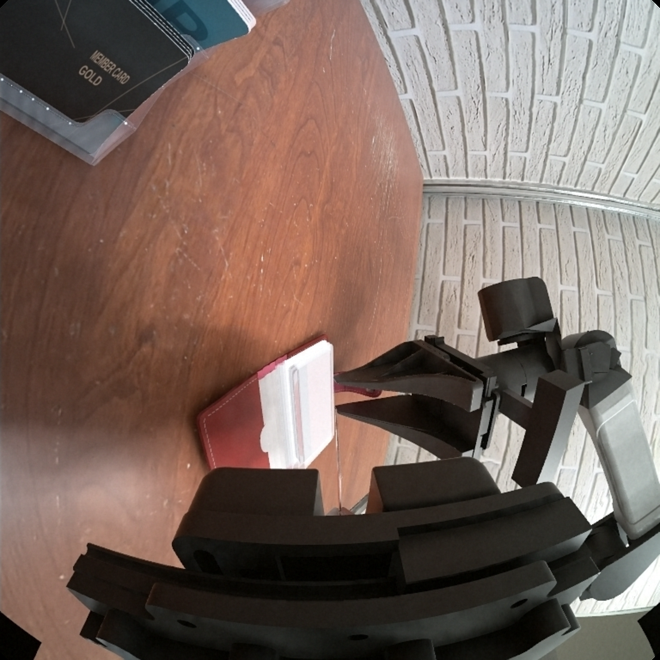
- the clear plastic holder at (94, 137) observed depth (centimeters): 7
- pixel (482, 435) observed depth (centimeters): 22
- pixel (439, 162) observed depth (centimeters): 64
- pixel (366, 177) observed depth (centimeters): 34
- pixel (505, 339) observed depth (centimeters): 28
